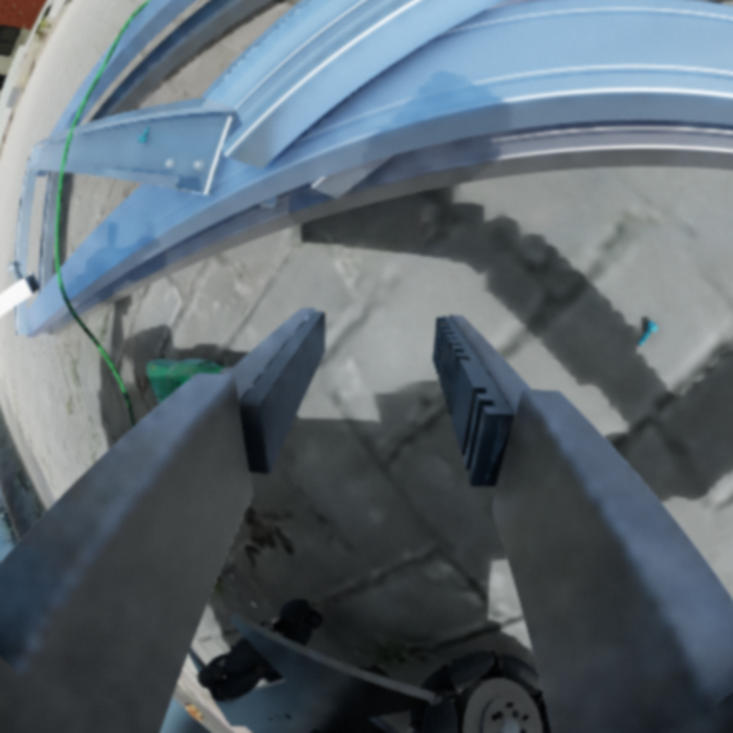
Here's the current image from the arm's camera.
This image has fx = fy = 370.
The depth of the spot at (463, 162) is 22.9 centimetres.
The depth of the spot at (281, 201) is 31.3 centimetres.
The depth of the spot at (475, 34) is 14.3 centimetres.
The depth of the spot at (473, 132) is 18.2 centimetres.
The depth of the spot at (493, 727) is 18.7 centimetres.
